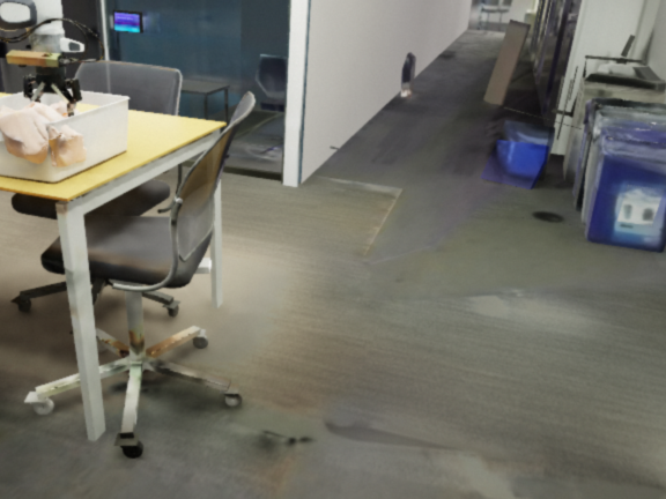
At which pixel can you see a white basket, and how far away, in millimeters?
[101,138], 1670 millimeters

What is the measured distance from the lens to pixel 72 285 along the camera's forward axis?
5.116 feet

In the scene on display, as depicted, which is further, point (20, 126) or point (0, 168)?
point (0, 168)

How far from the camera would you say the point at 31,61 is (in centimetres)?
151.3

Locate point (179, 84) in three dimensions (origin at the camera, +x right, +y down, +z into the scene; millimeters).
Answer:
(-592, -628, 2340)

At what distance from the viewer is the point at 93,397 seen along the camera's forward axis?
1.722 m

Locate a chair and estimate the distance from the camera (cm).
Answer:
(117, 253), 173.0 cm

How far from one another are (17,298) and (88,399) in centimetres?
85.5

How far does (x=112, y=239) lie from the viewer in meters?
1.810

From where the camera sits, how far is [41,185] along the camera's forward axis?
4.969 ft

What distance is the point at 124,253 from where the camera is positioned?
1.733 m

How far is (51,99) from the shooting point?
1.839 metres

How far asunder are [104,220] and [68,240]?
43.6 centimetres

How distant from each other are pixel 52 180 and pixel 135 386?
26.36 inches

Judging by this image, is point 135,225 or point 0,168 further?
point 135,225

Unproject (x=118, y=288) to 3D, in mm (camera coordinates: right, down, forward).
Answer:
(-566, 101, 1600)

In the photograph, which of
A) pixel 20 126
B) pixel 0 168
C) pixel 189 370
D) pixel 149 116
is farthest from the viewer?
pixel 149 116

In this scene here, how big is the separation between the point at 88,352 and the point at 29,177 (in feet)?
1.614

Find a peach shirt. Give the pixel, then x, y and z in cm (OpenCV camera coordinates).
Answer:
(19, 135), at (-74.8, -26.9, 144.1)

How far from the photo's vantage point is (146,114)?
2283 millimetres
